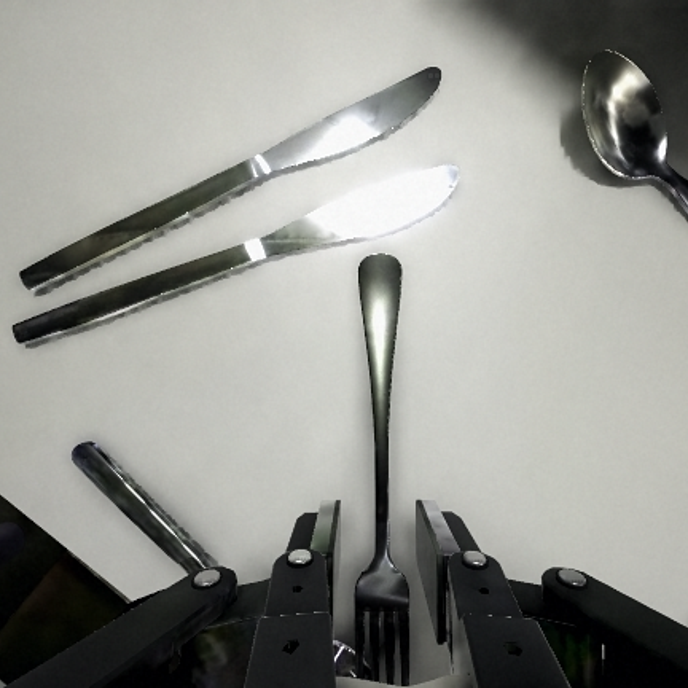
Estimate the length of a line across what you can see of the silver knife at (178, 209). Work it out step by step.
Actual size ≈ 21.2 cm
Edge pixels: (24, 285), (439, 83)
Apparent size = √((439 − 24)² + (285 − 83)²) = 462 px
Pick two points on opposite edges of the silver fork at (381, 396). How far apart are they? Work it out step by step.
Actual size ≈ 16.1 cm
Edge pixels: (381, 253), (381, 611)
Apparent size = 611 − 253 = 358 px
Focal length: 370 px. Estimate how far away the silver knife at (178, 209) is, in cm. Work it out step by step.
Distance from the camera = focal length × actual size ÷ apparent size = 370 × 21.2 ÷ 462 = 17.0 cm
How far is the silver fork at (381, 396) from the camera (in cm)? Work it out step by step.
Distance from the camera = focal length × actual size ÷ apparent size = 370 × 16.1 ÷ 358 = 16.6 cm
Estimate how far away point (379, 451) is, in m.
0.162
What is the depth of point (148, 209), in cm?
17.0
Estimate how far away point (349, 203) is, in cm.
17.1
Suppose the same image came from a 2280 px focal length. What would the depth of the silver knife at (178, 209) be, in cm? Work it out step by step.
Distance from the camera = focal length × actual size ÷ apparent size = 2280 × 21.2 ÷ 462 = 104.6 cm
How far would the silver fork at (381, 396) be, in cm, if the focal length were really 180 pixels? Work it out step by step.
Distance from the camera = focal length × actual size ÷ apparent size = 180 × 16.1 ÷ 358 = 8.1 cm
